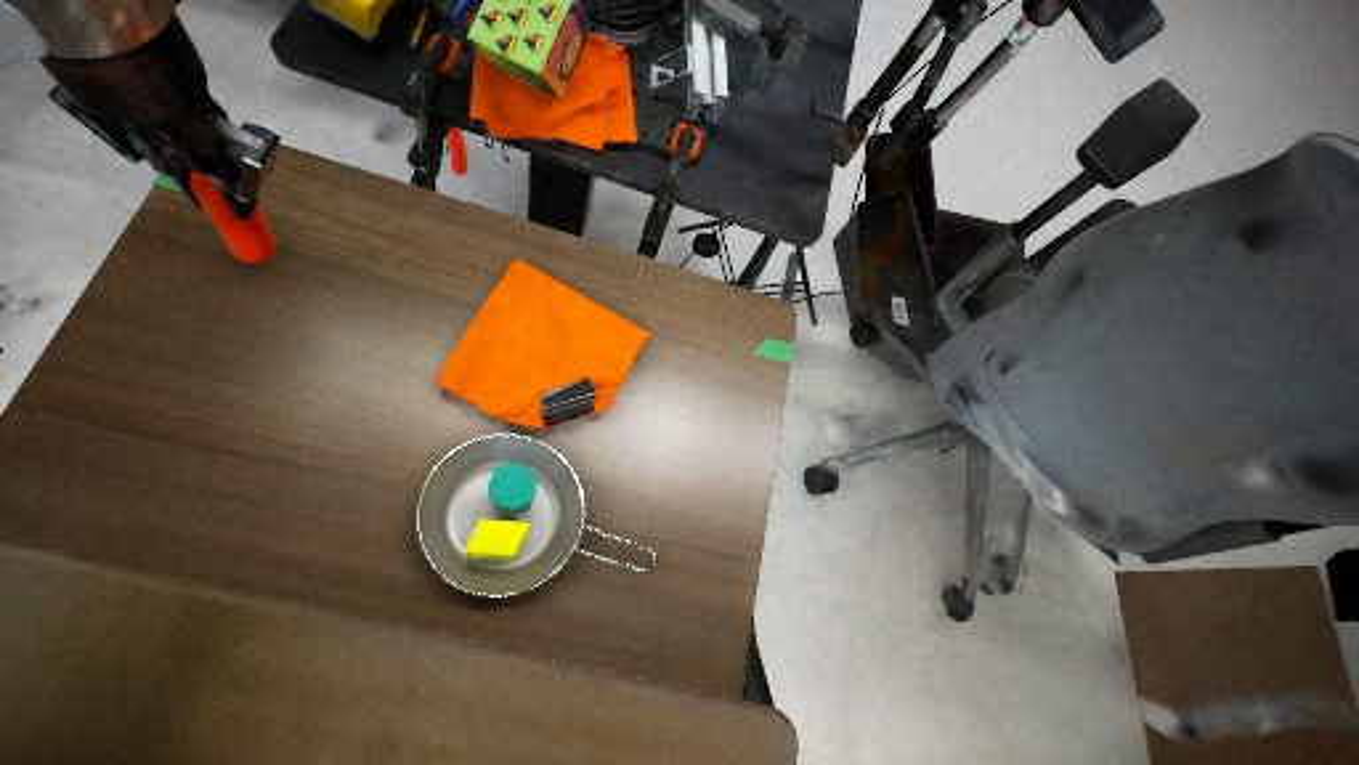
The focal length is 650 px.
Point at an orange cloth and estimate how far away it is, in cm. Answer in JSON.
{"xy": [521, 107], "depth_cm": 66.9}
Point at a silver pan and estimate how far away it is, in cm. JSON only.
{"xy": [460, 479], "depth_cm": 56.4}
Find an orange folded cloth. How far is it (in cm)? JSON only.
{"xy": [524, 373], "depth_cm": 59.6}
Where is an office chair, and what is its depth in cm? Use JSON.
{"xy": [1174, 306], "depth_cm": 70.7}
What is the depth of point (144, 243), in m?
0.577
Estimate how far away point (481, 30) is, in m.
0.600
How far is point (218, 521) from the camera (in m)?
0.515
